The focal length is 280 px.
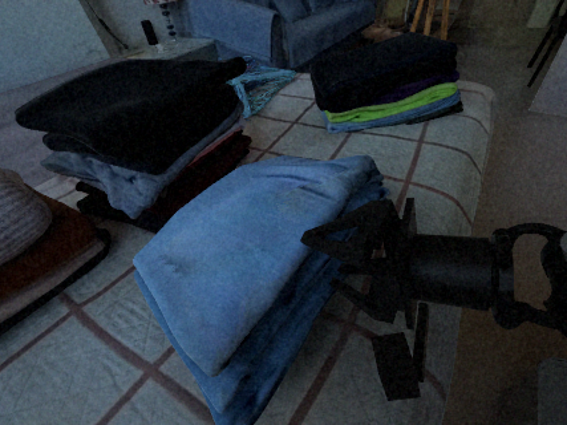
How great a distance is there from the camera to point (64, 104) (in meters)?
0.457

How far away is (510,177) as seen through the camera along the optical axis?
1292 mm

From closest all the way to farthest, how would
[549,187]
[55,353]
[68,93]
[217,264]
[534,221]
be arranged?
[217,264]
[55,353]
[68,93]
[534,221]
[549,187]

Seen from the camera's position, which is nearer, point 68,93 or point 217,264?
point 217,264

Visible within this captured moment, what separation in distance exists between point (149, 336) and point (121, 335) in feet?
0.136

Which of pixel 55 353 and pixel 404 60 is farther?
pixel 404 60

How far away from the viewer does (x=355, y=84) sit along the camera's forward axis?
2.064 feet

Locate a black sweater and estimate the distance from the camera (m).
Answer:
(105, 117), 0.396 m

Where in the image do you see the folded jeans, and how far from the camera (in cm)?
(199, 278), 28.1 cm

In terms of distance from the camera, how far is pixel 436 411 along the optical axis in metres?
0.320

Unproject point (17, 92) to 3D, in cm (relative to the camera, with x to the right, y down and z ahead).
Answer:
(-127.2, -57.7, 138.2)

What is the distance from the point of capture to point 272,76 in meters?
1.079

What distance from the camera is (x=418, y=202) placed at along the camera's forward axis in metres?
0.508

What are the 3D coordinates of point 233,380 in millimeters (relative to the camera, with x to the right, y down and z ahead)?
(-41, 138, 230)

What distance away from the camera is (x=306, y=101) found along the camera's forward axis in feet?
2.990

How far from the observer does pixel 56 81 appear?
4.798ft

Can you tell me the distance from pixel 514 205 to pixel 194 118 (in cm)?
133.7

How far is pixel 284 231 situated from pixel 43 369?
14.35 inches

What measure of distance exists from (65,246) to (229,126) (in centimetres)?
34.2
